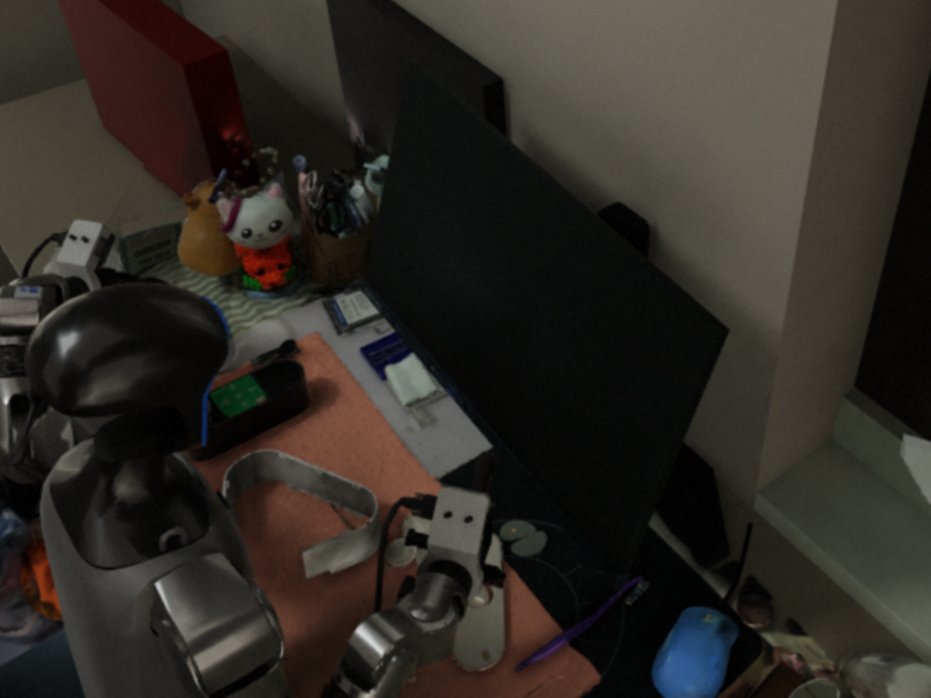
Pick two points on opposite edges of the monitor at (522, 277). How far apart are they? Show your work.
Physical span ≈ 62.3 cm
Opposite edges: (395, 127), (721, 513)
Apparent span = √((721 - 395)² + (513 - 127)²) = 505 px
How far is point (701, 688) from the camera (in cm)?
112.1
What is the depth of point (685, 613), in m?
1.190
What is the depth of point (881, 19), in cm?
93.2
